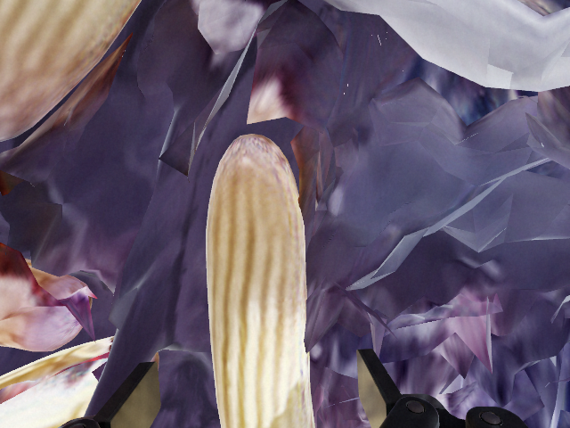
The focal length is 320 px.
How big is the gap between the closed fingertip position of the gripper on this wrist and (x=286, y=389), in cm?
1.9

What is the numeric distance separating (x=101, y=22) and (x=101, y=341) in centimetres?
17.1

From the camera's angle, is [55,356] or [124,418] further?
[55,356]

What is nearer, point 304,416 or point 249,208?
point 249,208

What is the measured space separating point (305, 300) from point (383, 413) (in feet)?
0.210

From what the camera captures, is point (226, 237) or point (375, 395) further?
point (226, 237)

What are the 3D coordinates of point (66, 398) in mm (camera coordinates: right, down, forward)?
(-115, 97, 169)

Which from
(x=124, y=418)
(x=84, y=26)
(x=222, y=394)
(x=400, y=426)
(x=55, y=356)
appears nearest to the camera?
(x=400, y=426)

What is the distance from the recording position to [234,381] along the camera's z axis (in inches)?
6.00

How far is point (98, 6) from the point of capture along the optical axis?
0.450ft

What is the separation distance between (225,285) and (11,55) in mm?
124

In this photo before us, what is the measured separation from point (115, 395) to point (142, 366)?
19mm

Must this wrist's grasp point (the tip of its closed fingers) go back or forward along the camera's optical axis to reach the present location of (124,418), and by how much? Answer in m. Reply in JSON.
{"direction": "back", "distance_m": 0.043}

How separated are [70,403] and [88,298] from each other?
0.058 meters

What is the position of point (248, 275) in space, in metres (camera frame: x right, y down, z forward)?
(-0.016, 0.026, 0.140)

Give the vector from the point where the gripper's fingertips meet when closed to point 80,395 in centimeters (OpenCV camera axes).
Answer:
(-9.7, 2.7, 2.0)

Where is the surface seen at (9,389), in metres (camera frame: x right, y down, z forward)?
(-0.144, 0.092, 0.169)

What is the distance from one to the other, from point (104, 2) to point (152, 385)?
0.163 m

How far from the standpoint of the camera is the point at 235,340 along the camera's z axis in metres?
0.147

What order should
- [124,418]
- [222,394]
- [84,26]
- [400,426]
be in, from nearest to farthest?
[400,426], [124,418], [84,26], [222,394]

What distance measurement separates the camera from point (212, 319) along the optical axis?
15.6 cm

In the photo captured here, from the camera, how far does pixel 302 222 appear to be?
5.96 inches

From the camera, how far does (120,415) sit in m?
0.106

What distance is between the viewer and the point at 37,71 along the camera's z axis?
13.2 centimetres

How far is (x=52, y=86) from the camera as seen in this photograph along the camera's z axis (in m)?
0.140

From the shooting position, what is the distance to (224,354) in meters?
0.152

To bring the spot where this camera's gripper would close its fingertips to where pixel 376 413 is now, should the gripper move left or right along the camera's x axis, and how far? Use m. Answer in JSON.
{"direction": "right", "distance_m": 0.044}
